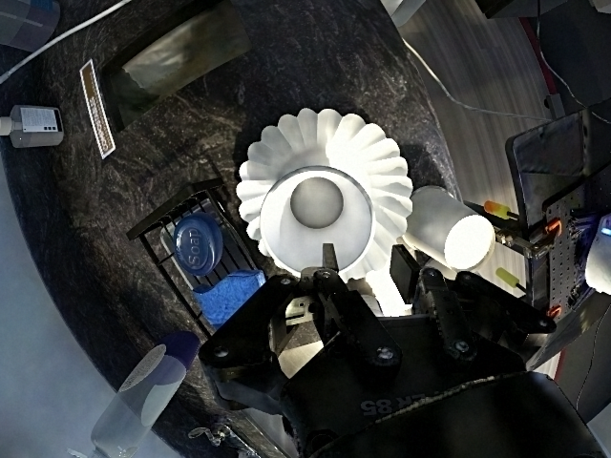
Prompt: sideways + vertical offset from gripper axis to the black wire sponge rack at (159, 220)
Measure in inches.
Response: In the gripper frame, pointing the fingers straight at the black wire sponge rack at (159, 220) calls for a shift of 8.7 inches to the left and 0.8 inches down.

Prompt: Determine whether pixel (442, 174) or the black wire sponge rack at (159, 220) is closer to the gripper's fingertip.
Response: In the comparison of pixel (442, 174) and the black wire sponge rack at (159, 220), the gripper's nearest is pixel (442, 174).

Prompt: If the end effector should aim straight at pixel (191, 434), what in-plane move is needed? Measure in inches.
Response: For the TCP to aim directly at pixel (191, 434), the required in-plane correction is 9.2 inches to the left and 14.9 inches down.

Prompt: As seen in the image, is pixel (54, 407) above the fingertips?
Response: No.

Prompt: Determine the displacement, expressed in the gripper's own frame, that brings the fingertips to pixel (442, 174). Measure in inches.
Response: Measured from the fingertips in gripper coordinates, pixel (442, 174) lies 5.5 inches to the right, 1.4 inches up and 6.4 inches forward.

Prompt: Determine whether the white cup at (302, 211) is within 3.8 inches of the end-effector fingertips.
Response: No.

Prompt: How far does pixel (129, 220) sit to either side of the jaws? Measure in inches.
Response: The lateral move that lines the hand up with pixel (129, 220) is 12.0 inches to the left.

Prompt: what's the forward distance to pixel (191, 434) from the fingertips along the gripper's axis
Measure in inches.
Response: Along where the gripper points, the separation between its tips and pixel (191, 434) is 1.9 inches.

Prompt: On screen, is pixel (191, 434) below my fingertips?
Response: Yes.

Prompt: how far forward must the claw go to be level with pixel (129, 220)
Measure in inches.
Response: Along the tool axis, pixel (129, 220) sits beyond the tool tip by 7.0 inches.

